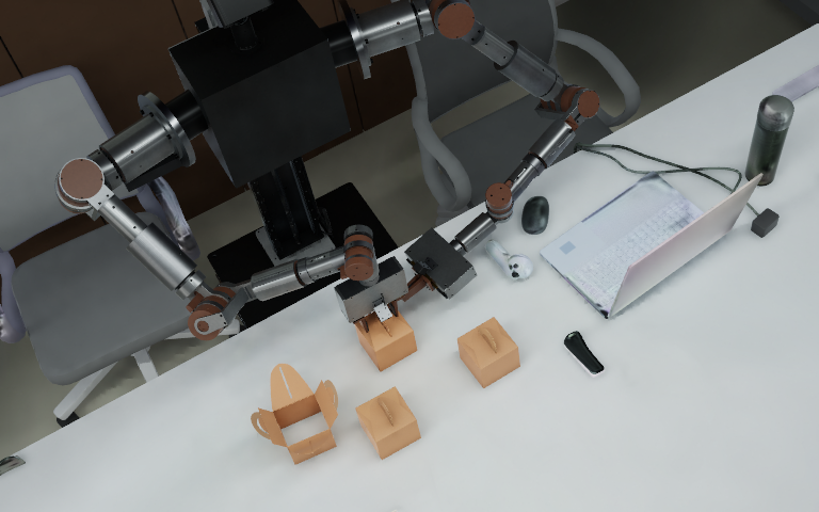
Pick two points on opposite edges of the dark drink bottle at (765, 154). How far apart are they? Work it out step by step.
Actual size ≈ 7.2 cm
Edge pixels: (749, 150), (780, 158)
Size in the image = √((780 - 749)² + (158 - 150)²) = 32 px
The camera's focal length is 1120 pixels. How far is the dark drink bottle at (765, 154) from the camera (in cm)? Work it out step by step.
Distance = focal length · actual size / size in the image = 1120 · 7.2 / 32 = 252.0 cm
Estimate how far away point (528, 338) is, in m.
2.474
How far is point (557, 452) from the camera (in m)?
2.306
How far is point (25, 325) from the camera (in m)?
3.102
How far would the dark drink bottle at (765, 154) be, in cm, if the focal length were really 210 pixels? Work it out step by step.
Distance = focal length · actual size / size in the image = 210 · 7.2 / 32 = 47.2 cm
